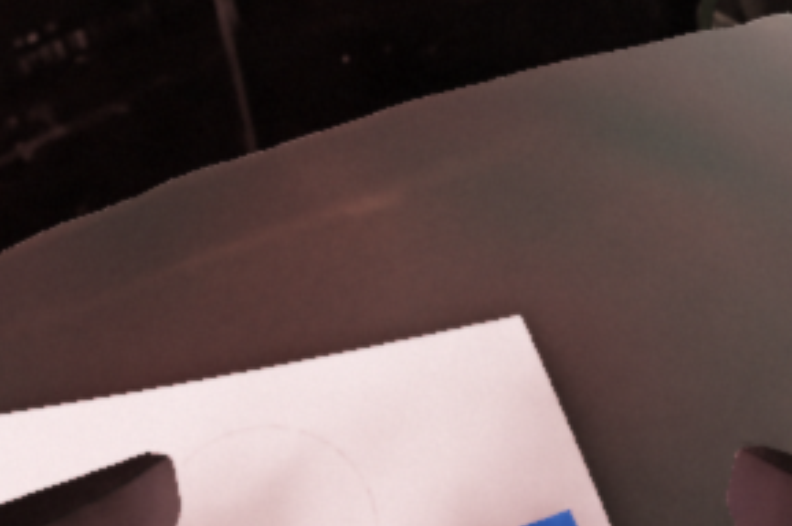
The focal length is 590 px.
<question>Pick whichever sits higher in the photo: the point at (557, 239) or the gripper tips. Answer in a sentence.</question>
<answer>In the photo, the point at (557, 239) appears higher than the gripper tips.</answer>
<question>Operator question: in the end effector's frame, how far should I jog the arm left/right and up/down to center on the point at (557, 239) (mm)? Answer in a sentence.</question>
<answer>To center the point at (557, 239) on the tool axis, the gripper moves 45 millimeters to the right and 20 millimeters up.</answer>
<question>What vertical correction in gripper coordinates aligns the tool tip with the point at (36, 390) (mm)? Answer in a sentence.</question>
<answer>The TCP, moving up or down in gripper coordinates to center on the point at (36, 390), needs to go 24 millimeters down.</answer>
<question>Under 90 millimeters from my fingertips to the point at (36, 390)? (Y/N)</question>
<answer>N.</answer>
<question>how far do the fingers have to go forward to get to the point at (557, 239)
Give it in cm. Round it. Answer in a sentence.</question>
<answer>The remaining forward travel before the fingers are even with the point at (557, 239) is 14 centimeters.</answer>
